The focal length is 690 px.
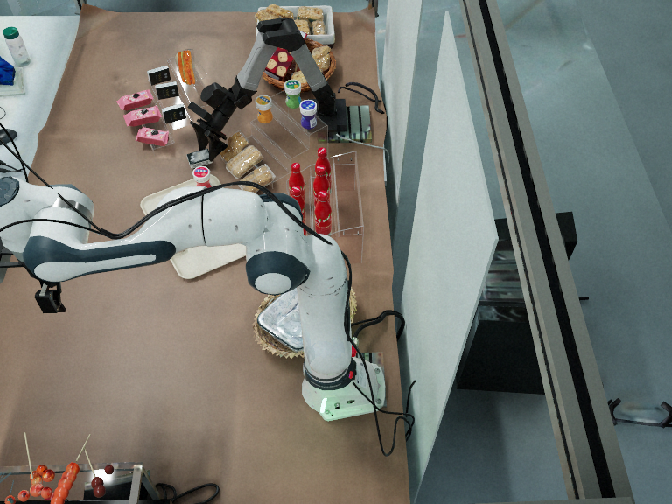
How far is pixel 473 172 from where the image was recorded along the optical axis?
3.665 feet

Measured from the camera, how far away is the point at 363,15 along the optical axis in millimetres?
2905

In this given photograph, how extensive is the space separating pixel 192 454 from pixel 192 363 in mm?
261

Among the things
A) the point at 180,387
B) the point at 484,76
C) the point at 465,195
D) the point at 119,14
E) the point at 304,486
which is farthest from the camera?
the point at 119,14

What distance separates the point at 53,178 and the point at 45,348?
662mm

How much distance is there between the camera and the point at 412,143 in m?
3.515

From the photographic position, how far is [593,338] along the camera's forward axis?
283.7 centimetres

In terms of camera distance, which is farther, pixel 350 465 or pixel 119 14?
pixel 119 14

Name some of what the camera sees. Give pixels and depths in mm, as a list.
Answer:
- pink pack (155, 137): 2368 mm

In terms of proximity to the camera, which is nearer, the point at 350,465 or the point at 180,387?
the point at 350,465

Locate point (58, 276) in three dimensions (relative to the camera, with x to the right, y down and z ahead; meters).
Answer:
(-0.485, 0.044, 1.221)

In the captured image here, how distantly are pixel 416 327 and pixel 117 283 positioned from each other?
0.913 meters

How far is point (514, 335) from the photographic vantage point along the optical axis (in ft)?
7.673

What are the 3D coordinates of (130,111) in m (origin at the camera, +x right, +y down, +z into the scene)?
(-0.719, -0.492, 2.444)

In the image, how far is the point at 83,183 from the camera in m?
2.329

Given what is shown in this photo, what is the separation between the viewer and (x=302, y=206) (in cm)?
210.8

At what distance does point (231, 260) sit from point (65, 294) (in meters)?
0.494

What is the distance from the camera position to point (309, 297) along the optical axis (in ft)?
4.735
